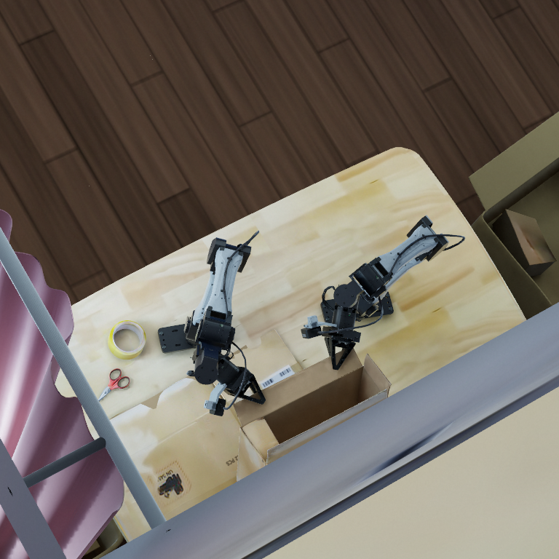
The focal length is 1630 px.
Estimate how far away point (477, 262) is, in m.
4.630
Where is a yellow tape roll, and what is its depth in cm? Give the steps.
Pixel: (125, 325)
Edges: (117, 357), (135, 322)
Apparent size = √((135 − 117)² + (357 − 322)²) = 39 px
Actual size ≈ 10.4 cm
Depth = focal length × actual size / apparent size = 1630 × 10.4 / 39 = 434.7 cm
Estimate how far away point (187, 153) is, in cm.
537.2
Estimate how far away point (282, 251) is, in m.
4.514
